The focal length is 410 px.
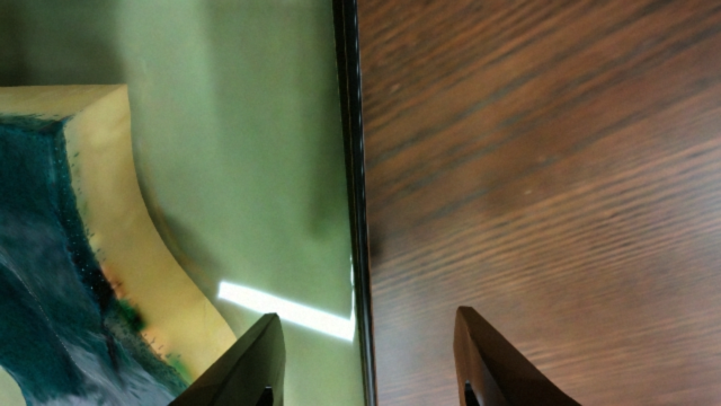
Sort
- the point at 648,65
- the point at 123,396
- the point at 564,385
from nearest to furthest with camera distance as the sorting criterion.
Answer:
1. the point at 648,65
2. the point at 123,396
3. the point at 564,385

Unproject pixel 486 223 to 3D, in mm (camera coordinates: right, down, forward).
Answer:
(33, 6, 110)

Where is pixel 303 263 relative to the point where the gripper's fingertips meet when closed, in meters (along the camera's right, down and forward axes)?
(-0.018, -0.015, 0.016)

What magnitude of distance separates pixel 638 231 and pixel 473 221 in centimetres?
4.0

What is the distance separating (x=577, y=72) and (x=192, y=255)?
0.357 ft

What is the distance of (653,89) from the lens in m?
0.088

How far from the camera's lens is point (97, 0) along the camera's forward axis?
0.292 feet

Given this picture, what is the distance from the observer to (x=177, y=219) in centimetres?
11.3

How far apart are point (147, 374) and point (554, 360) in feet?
0.385

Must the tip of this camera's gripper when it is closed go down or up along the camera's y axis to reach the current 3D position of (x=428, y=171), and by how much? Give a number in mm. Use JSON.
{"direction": "up", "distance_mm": 39}

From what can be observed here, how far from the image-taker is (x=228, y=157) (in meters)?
0.102

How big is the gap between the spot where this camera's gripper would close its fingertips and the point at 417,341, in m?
0.042

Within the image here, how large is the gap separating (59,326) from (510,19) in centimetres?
12.9

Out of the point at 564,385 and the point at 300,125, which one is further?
the point at 564,385

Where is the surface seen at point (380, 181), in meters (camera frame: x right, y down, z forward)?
(0.005, -0.006, 0.109)

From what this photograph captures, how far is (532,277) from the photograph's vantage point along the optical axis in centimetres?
11.5

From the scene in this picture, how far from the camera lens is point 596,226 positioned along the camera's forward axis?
0.105 metres

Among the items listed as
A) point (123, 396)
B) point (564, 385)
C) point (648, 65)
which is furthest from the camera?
point (564, 385)

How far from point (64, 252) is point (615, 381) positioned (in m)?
0.157

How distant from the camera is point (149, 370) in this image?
106mm

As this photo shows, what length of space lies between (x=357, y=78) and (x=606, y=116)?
6.9cm

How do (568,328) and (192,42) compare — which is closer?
(192,42)

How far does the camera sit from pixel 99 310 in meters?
0.103

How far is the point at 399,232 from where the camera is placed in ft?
0.378

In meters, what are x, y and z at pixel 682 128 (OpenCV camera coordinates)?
(0.071, -0.017, 0.091)

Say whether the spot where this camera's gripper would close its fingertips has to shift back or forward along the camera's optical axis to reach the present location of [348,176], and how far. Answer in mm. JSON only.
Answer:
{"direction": "back", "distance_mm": 36}

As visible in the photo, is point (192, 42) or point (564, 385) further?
point (564, 385)
